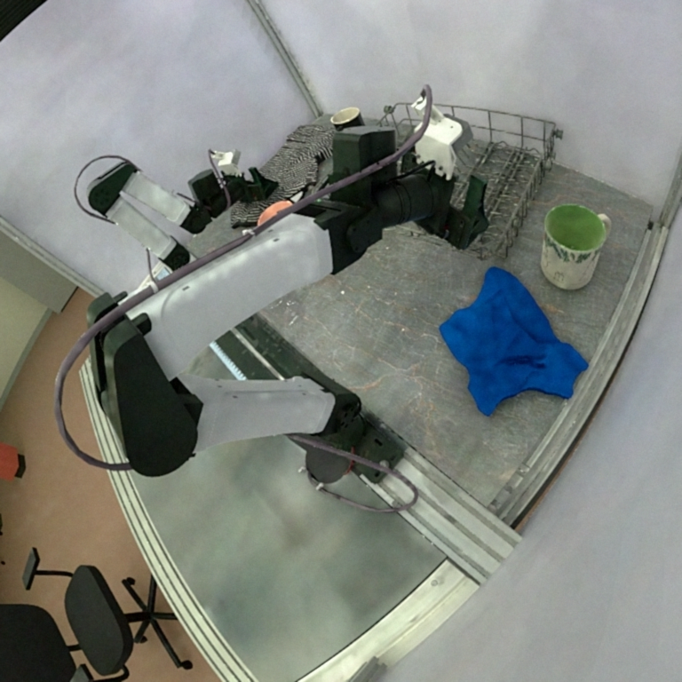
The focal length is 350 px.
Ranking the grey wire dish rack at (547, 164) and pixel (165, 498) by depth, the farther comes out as pixel (165, 498).
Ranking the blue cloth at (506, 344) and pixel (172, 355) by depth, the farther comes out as the blue cloth at (506, 344).
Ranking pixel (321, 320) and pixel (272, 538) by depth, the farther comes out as pixel (321, 320).
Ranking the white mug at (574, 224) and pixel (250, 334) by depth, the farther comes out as pixel (250, 334).
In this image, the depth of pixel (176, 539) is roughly sixty centimetres.
